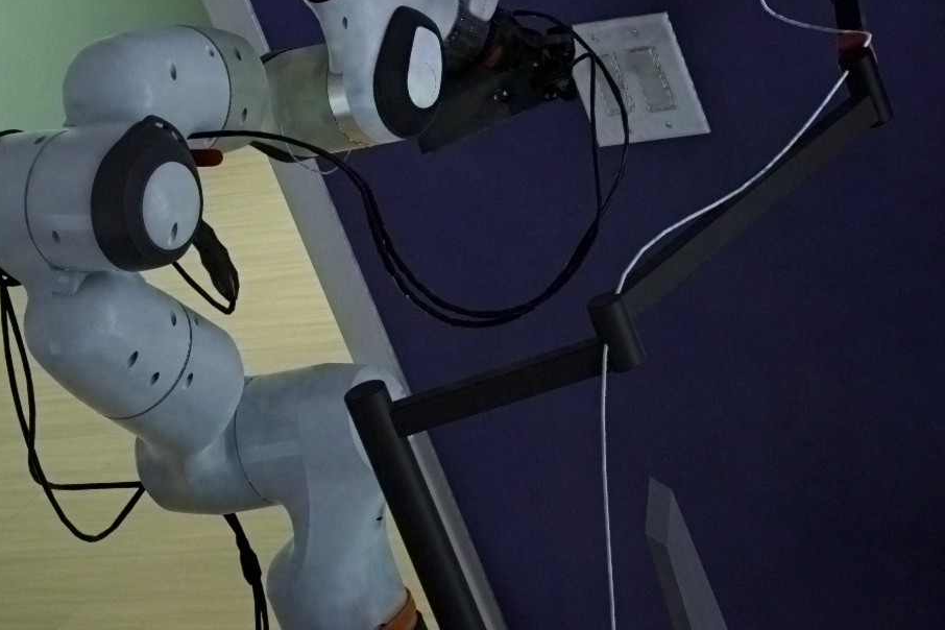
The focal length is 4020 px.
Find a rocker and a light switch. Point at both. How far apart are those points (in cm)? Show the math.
Rocker: at (643, 59), depth: about 376.9 cm
Light switch: at (599, 35), depth: about 378.8 cm
Difference in the image plane: about 4.6 cm
Depth difference = 378.8 - 376.9 = 1.9 cm
Straight-line distance = sqrt(difference in the image plane^2 + depth difference^2) = sqrt(4.6^2 + 1.9^2) = 5.0 cm
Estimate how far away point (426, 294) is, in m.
3.285
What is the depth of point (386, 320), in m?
4.131
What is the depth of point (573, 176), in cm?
389.6
